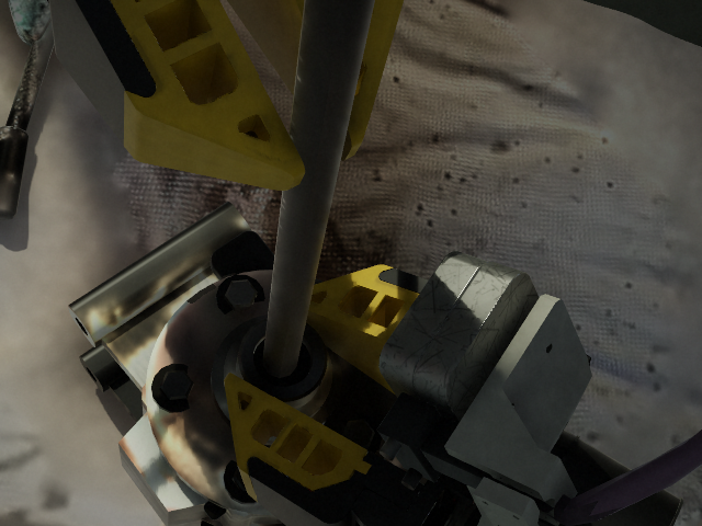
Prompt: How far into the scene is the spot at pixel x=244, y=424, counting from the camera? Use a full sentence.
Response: The spot at pixel x=244, y=424 appears at a camera distance of 39.7 cm.

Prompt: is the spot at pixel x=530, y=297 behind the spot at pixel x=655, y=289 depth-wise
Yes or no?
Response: No

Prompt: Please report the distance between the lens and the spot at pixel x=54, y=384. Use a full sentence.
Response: From the viewpoint of this photo, the spot at pixel x=54, y=384 is 56.8 cm away.

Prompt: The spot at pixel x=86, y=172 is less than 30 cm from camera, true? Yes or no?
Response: No

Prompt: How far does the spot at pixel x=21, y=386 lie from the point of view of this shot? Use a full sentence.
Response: Looking through the camera, the spot at pixel x=21, y=386 is about 56.5 cm away.

